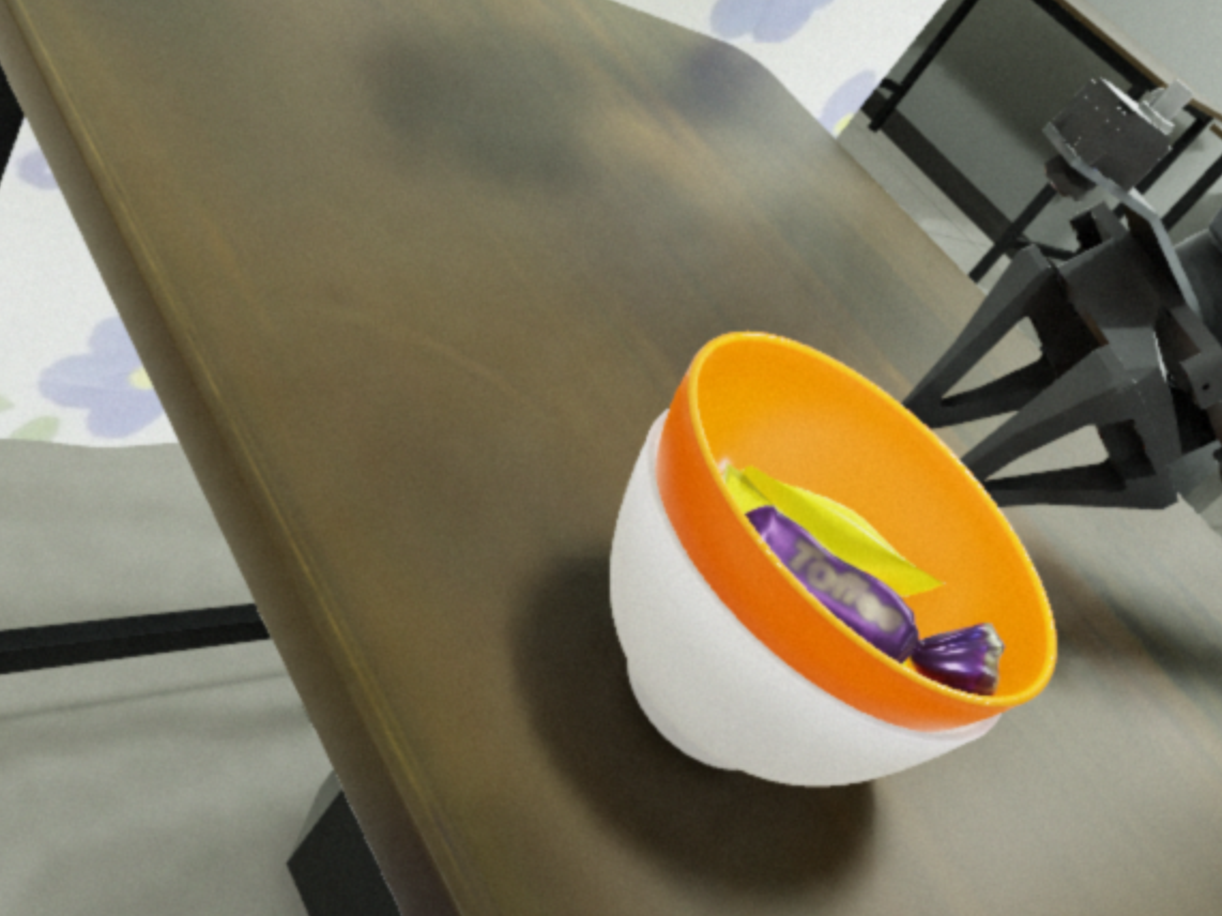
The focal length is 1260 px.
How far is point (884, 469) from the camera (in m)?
0.371
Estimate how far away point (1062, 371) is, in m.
0.489
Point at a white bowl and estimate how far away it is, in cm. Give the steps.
Position in the image: (683, 670)
Endpoints: (616, 527), (886, 774)
Span in pixels = sqrt((886 - 616)^2 + (774 - 527)^2) = 366 px
Physical span ≈ 8.7 cm
Depth = focal length * physical span / span in pixels = 1260 * 8.7 / 366 = 30.0 cm
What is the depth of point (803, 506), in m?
0.326
